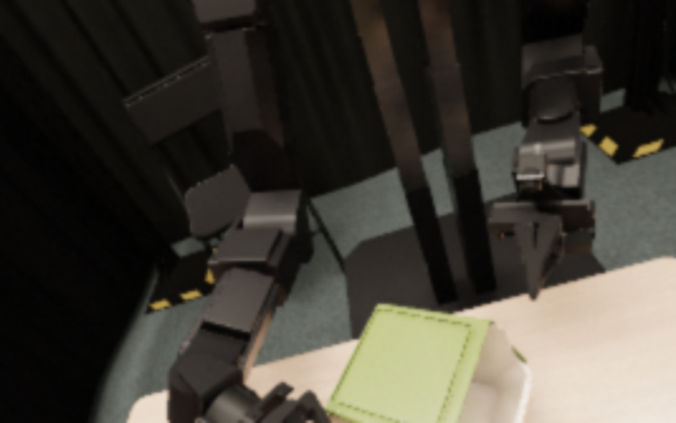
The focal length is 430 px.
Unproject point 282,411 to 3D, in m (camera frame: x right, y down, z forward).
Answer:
(-0.049, 0.176, 0.353)

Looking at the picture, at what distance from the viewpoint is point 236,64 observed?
57.4cm

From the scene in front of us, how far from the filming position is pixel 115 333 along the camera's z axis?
179.6cm

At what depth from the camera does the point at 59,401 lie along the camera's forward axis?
1404 mm

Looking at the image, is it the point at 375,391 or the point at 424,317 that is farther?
the point at 424,317

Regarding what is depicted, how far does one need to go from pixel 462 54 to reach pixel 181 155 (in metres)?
1.31

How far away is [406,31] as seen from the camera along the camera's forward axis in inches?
72.09

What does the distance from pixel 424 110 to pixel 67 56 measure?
1.49 metres

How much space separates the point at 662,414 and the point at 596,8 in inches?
71.43

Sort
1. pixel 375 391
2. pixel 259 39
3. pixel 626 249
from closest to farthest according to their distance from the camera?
pixel 375 391, pixel 259 39, pixel 626 249

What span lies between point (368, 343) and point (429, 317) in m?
0.07

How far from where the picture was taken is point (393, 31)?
1.83 metres

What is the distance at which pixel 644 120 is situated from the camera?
1.76m

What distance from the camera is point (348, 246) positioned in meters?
1.78

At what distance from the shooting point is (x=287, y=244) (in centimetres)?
60.6

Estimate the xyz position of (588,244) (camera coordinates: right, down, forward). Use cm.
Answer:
(27.0, 4.1, 48.2)
